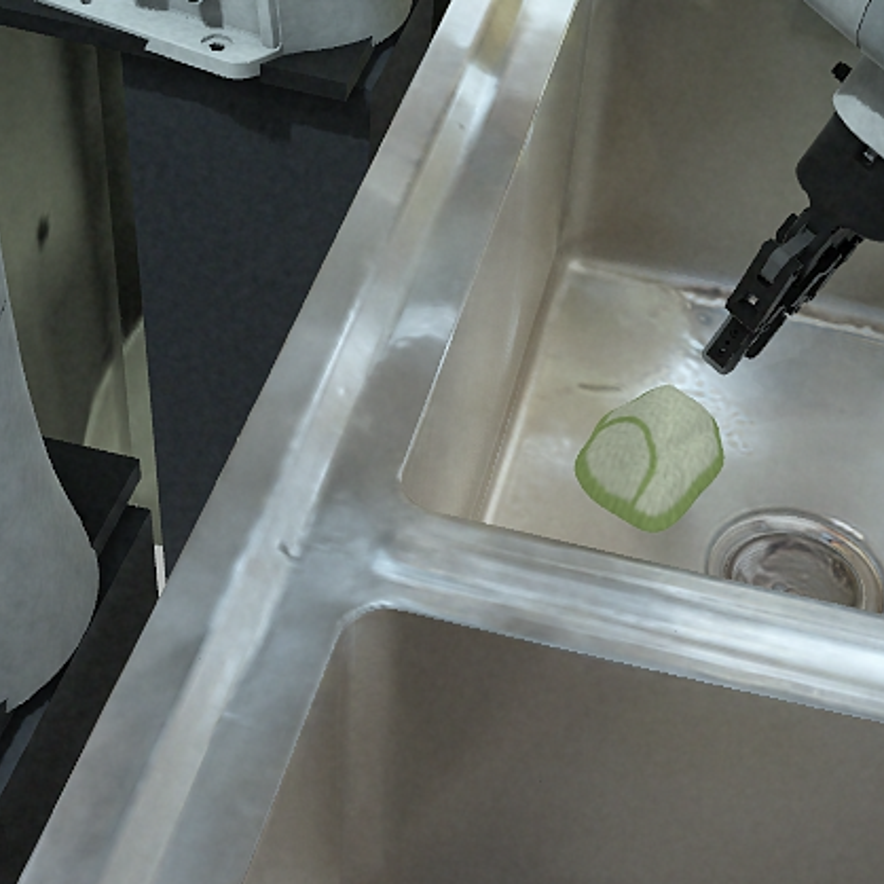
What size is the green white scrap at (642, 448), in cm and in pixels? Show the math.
Actual span ≈ 7.9 cm
Edge pixels: (604, 416), (698, 496)
Span in the image = √((698 - 604)² + (496 - 416)²) = 123 px
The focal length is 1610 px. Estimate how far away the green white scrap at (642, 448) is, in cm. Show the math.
Depth = focal length · actual span / span in the image = 1610 · 7.9 / 123 = 103.4 cm
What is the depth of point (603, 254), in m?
1.146
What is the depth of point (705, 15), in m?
1.007
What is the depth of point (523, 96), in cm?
86.8
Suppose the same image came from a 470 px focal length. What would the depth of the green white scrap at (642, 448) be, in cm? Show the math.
Depth = focal length · actual span / span in the image = 470 · 7.9 / 123 = 30.2 cm
